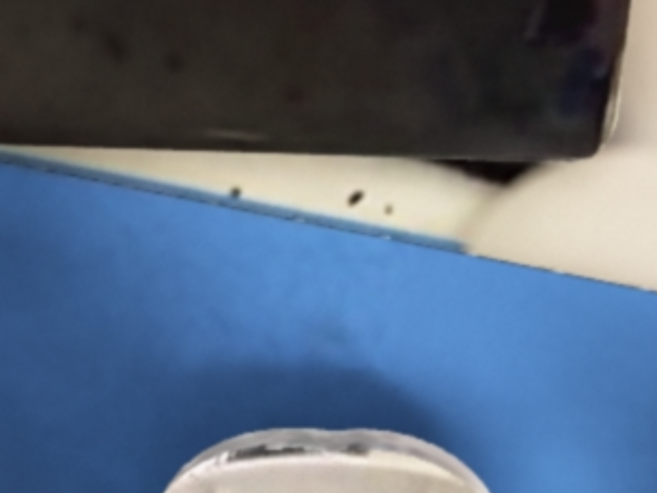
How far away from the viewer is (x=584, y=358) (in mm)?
130

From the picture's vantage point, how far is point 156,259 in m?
0.133

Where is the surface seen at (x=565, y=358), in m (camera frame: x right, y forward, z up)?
(0.052, 0.130, -0.024)

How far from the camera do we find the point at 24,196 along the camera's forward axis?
13.2 centimetres

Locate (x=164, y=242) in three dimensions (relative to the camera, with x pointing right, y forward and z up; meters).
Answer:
(-0.034, 0.132, 0.001)

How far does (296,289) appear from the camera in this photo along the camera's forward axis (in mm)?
132

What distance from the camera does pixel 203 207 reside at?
0.130 metres

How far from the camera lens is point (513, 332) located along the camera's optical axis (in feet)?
0.427

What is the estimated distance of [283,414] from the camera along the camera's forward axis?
137 mm

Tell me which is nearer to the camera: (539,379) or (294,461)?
(294,461)

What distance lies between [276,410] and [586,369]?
0.068 m

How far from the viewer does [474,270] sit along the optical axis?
129mm

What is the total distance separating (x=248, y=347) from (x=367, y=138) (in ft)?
0.168

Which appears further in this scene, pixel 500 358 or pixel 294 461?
pixel 500 358

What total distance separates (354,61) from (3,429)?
110mm

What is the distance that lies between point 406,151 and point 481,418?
0.061 meters

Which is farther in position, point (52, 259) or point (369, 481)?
point (52, 259)

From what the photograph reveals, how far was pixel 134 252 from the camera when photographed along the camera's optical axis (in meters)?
0.133

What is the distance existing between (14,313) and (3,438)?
3.0cm

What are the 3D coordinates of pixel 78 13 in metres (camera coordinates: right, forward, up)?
(-0.045, 0.120, 0.042)

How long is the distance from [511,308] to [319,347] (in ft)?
0.137
